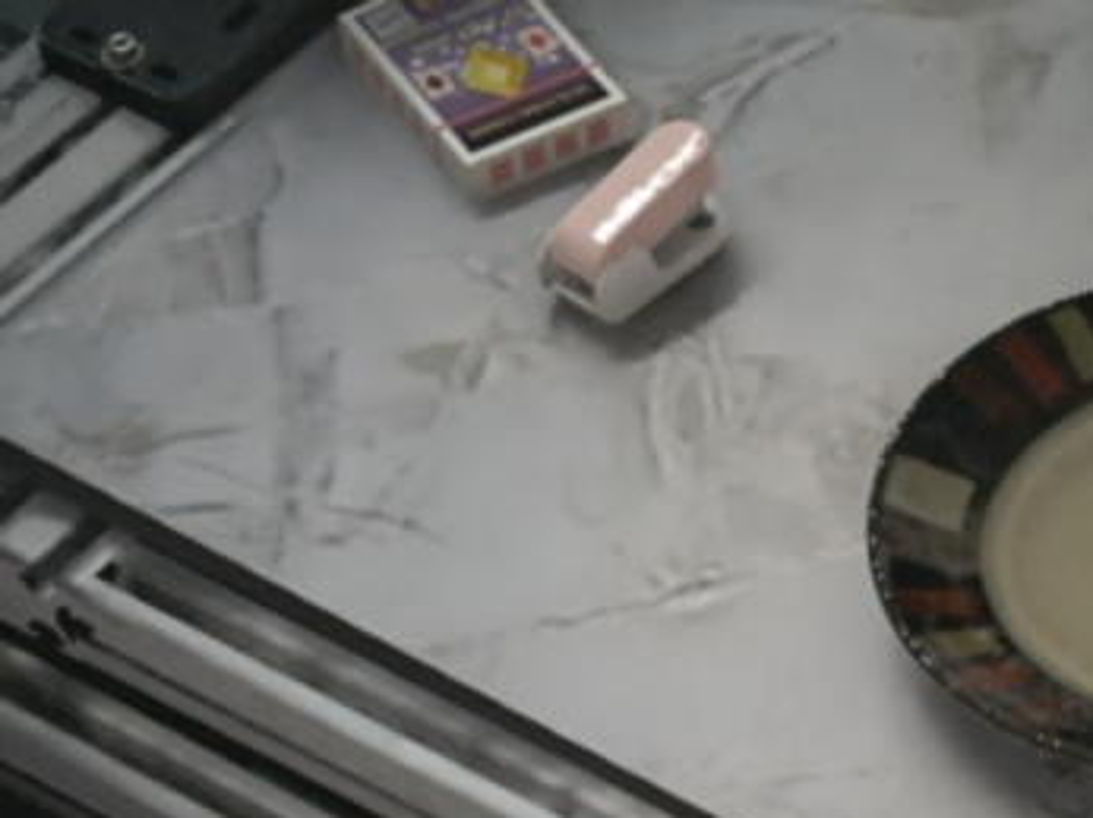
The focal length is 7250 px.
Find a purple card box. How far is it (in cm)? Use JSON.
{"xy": [529, 83], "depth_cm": 237.4}
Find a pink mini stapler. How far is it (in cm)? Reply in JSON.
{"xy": [664, 206], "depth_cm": 230.7}
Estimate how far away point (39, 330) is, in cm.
232.0
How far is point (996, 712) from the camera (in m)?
2.152
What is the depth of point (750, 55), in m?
2.408
